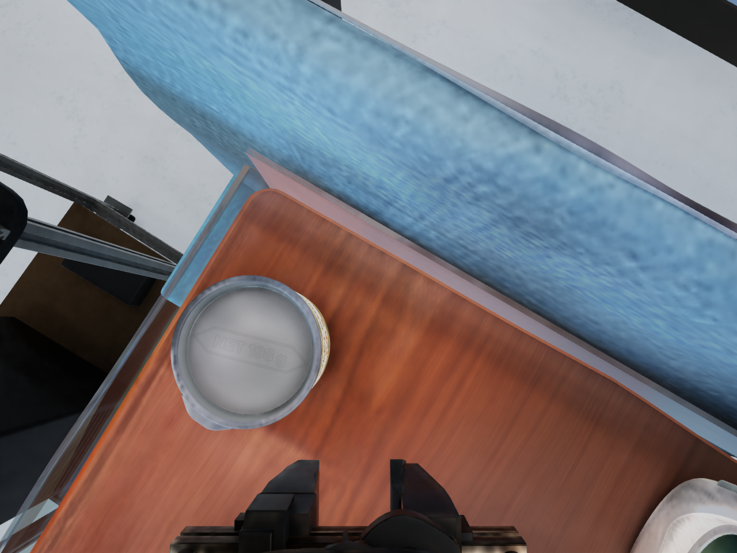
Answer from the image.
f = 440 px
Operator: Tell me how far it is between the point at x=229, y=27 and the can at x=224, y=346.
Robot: 12.7 cm
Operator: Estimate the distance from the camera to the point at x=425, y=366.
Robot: 24.4 cm, roughly.
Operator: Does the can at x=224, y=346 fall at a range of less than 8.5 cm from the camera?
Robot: No.
